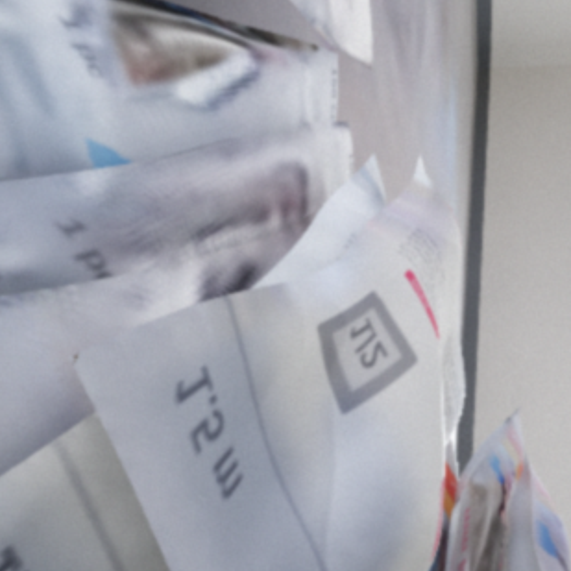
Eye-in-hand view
* **more remote of the spot at pixel (298,496) and the spot at pixel (401,324):** the spot at pixel (401,324)
* **more remote of the spot at pixel (211,527) and the spot at pixel (196,98):** the spot at pixel (196,98)
* **more remote of the spot at pixel (418,468) and the spot at pixel (224,479):** the spot at pixel (418,468)
* **the spot at pixel (298,496)–the spot at pixel (211,527) distance:** 1.2 inches
* **camera depth of the spot at pixel (185,242):** 5.4 inches
* **3D dist the spot at pixel (401,324) to the spot at pixel (185,242):** 2.7 inches
